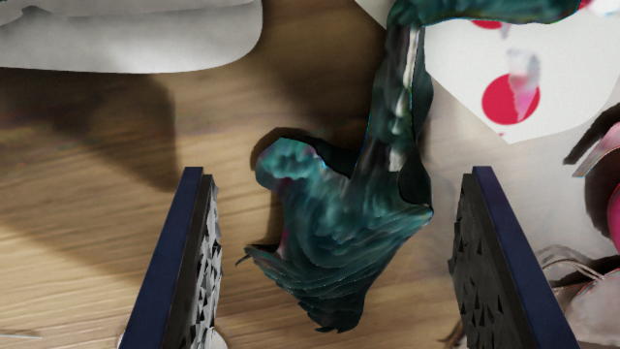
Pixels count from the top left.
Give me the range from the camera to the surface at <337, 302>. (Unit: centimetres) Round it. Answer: around 18 cm
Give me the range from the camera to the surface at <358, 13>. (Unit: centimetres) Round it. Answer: around 14 cm
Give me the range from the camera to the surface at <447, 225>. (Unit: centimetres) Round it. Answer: around 17 cm
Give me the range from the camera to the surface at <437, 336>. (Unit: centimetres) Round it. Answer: around 19 cm
